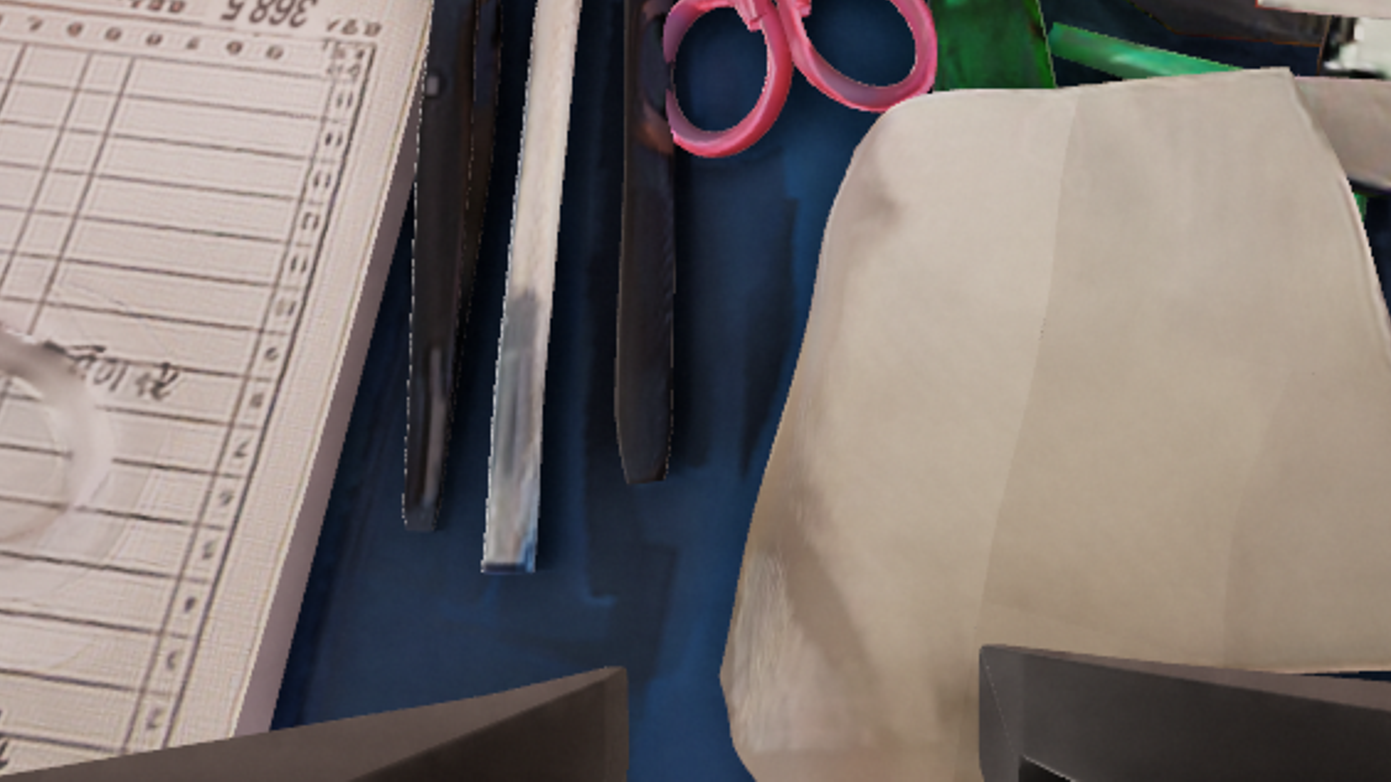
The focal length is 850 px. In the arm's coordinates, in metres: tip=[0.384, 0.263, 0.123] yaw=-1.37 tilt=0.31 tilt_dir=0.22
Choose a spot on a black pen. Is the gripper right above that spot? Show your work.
Black pen: at (644, 262)
Going straight down, the gripper lands at: (789, 672)
Offset right in the image ≈ -0.024 m
Offset up in the image ≈ 0.066 m
Image right, in the arm's axes = (cos(yaw), sin(yaw)) = (cos(-1.37), sin(-1.37)) = (0.199, -0.980)
Image up, in the arm's axes = (-sin(yaw), cos(yaw)) = (0.980, 0.199)
Move = offset right × image right + offset up × image up = -0.024 × (0.199, -0.980) + 0.066 × (0.980, 0.199) = (0.060, 0.037) m
New position = tip + move = (0.384, 0.263) + (0.060, 0.037) = (0.444, 0.300) m
Length of the move = √(0.060² + 0.037²) = 0.070 m
Lined up (within 0.02 m)? 0.070 ≥ 0.02, so no
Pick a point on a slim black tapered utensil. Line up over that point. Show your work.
Slim black tapered utensil: at (450, 104)
Going straight down, the gripper lands at: (789, 672)
Offset right in the image ≈ -0.059 m
Offset up in the image ≈ 0.094 m
Image right, in the arm's axes = (cos(yaw), sin(yaw)) = (cos(-1.37), sin(-1.37)) = (0.199, -0.980)
Image up, in the arm's axes = (-sin(yaw), cos(yaw)) = (0.980, 0.199)
Move = offset right × image right + offset up × image up = -0.059 × (0.199, -0.980) + 0.094 × (0.980, 0.199) = (0.080, 0.077) m
New position = tip + move = (0.384, 0.263) + (0.080, 0.077) = (0.464, 0.340) m
Length of the move = √(0.080² + 0.077²) = 0.111 m
Lined up before moving (within 0.02 m)? 0.111 ≥ 0.02, so no
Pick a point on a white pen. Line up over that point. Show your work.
White pen: at (551, 112)
Going straight down, the gripper lands at: (789, 672)
Offset right in the image ≈ -0.042 m
Offset up in the image ≈ 0.094 m
Image right, in the arm's axes = (cos(yaw), sin(yaw)) = (cos(-1.37), sin(-1.37)) = (0.199, -0.980)
Image up, in the arm's axes = (-sin(yaw), cos(yaw)) = (0.980, 0.199)
Move = offset right × image right + offset up × image up = -0.042 × (0.199, -0.980) + 0.094 × (0.980, 0.199) = (0.084, 0.060) m
New position = tip + move = (0.384, 0.263) + (0.084, 0.060) = (0.468, 0.323) m
Length of the move = √(0.084² + 0.060²) = 0.103 m
Lined up before moving (within 0.02 m)? 0.103 ≥ 0.02, so no
